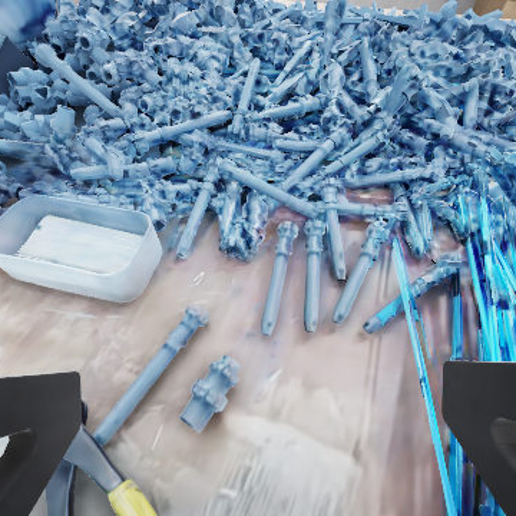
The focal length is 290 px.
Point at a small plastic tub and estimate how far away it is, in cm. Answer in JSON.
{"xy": [19, 222], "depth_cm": 23.8}
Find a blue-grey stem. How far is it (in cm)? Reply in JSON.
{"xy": [284, 234], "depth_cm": 24.4}
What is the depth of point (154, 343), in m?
0.204
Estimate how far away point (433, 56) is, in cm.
30.8
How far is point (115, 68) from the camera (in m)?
0.293
